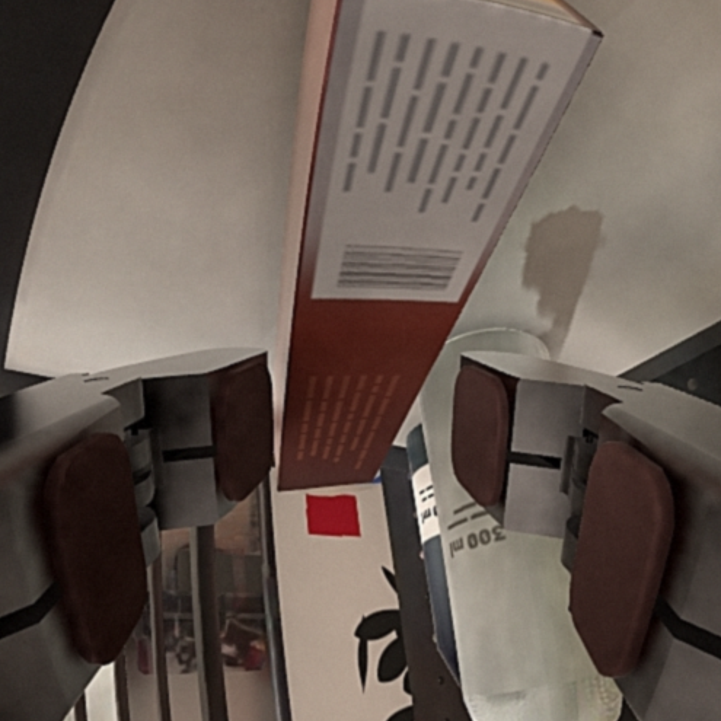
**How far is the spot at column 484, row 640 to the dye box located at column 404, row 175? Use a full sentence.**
The spot at column 484, row 640 and the dye box located at column 404, row 175 are 13.6 cm apart.

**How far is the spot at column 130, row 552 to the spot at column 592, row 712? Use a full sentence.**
The spot at column 130, row 552 and the spot at column 592, row 712 are 14.3 cm apart.

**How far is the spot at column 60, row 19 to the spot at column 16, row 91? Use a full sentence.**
The spot at column 60, row 19 and the spot at column 16, row 91 are 2.1 cm apart.

